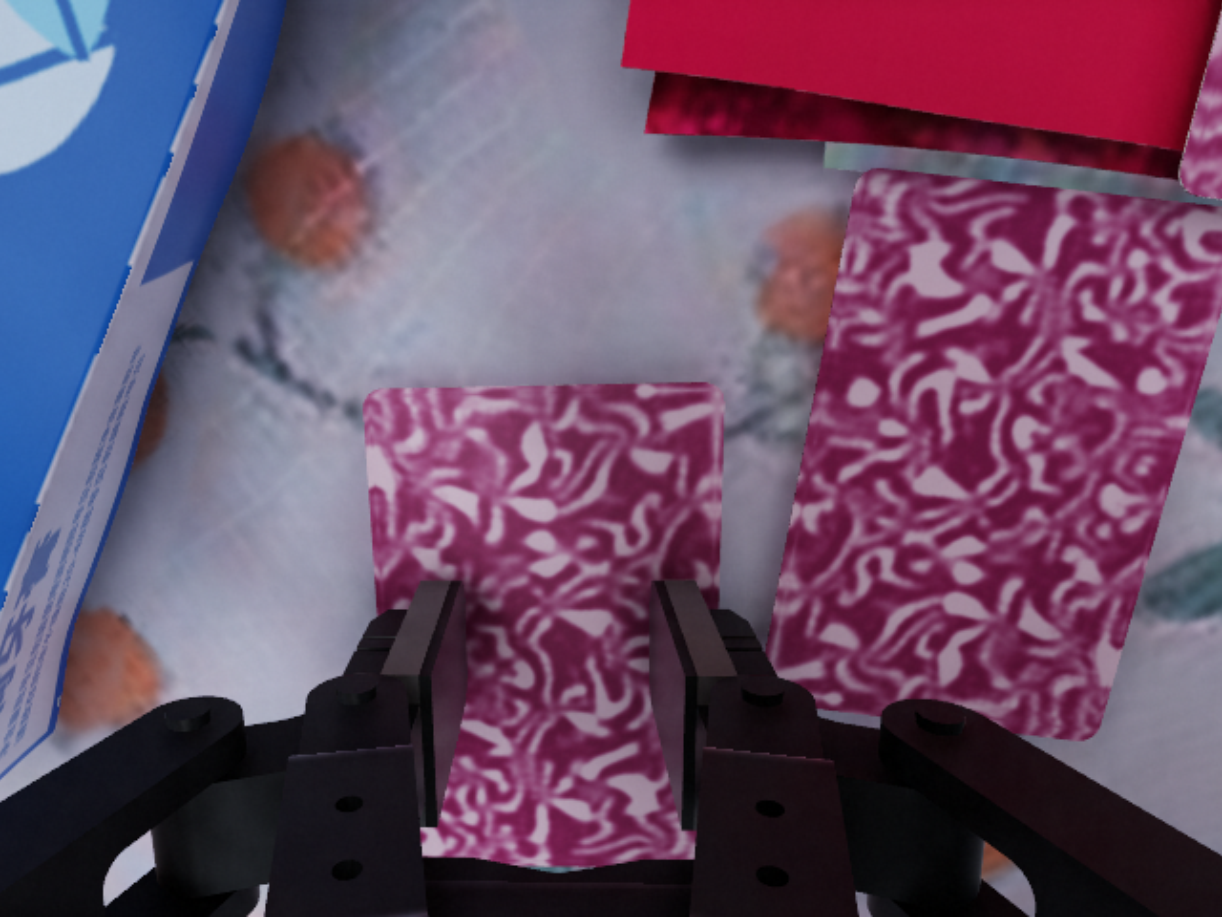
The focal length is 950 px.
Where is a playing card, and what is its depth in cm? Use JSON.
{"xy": [957, 444], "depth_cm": 14.8}
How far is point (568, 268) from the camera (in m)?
0.147
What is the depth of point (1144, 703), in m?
0.159
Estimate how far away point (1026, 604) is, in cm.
15.4
